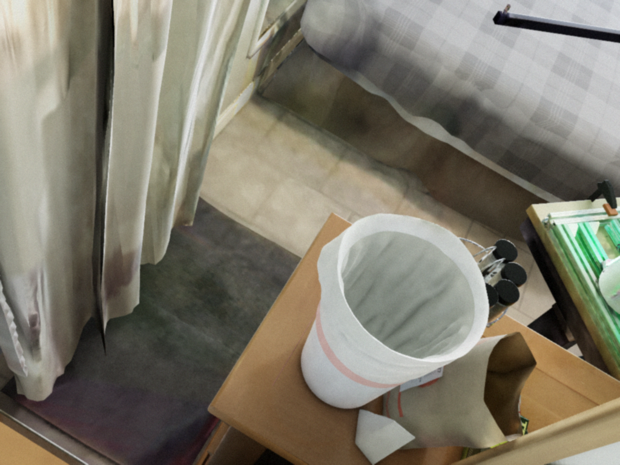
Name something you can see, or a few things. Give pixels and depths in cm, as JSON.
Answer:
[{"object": "white trash bin", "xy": [393, 302], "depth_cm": 110.2}, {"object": "small white wedge", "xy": [384, 435], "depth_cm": 104.1}]

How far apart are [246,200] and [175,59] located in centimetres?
111.3

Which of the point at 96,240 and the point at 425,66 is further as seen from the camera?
the point at 425,66

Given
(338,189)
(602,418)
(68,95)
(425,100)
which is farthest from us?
(338,189)

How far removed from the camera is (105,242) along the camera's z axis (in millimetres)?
1495

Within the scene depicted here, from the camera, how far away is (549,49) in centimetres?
239.9

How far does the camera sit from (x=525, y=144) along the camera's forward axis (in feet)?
7.340

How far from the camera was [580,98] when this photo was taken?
2.275 meters

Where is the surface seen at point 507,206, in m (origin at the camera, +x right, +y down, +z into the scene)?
(0.801, -0.107, 2.548)

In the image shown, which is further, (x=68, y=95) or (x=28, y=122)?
(x=68, y=95)

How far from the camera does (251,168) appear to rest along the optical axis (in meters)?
2.514

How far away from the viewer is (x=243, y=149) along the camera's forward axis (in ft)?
8.379

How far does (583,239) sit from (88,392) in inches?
57.63

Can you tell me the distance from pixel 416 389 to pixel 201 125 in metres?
1.011

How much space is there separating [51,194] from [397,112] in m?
1.611

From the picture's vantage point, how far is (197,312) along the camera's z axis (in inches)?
82.80

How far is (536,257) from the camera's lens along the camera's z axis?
171.4 cm

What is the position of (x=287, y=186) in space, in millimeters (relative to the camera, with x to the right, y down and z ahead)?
(-88, -183, 2515)
